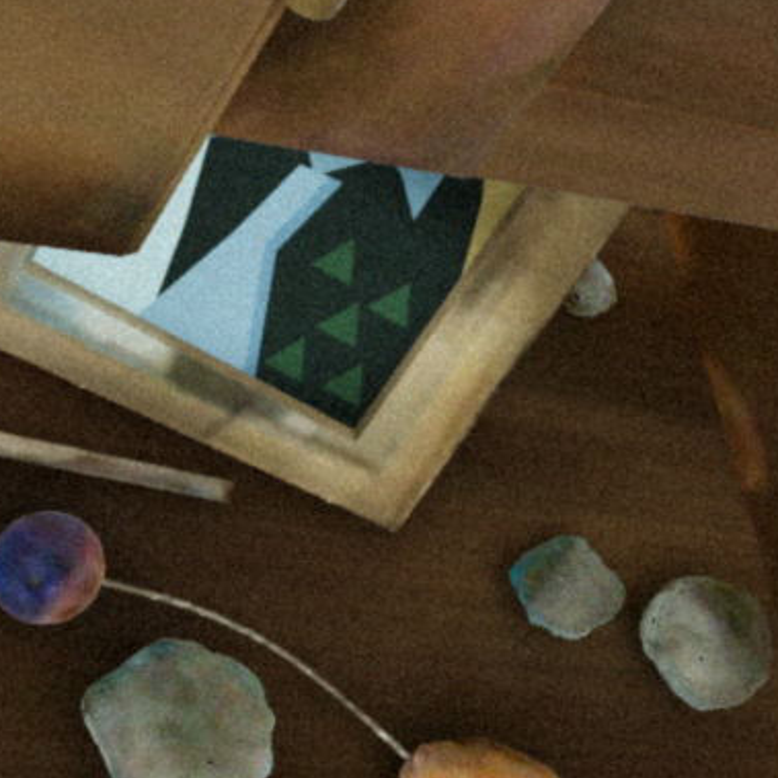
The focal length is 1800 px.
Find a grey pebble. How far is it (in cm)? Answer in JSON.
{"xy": [549, 588], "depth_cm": 58.8}
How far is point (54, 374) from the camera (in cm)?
56.2
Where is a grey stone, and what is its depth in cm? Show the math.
Pixel: (713, 631)
Opposite edges: (660, 589), (758, 687)
Span in the image = sqrt((758 - 660)^2 + (687 - 589)^2) = 139 px
True span ≈ 4.8 cm
Depth = focal length * true span / span in the image = 1800 * 4.8 / 139 = 62.2 cm
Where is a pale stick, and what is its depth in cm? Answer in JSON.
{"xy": [48, 454], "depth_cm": 54.0}
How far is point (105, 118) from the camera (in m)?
0.16
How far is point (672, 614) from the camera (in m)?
0.60
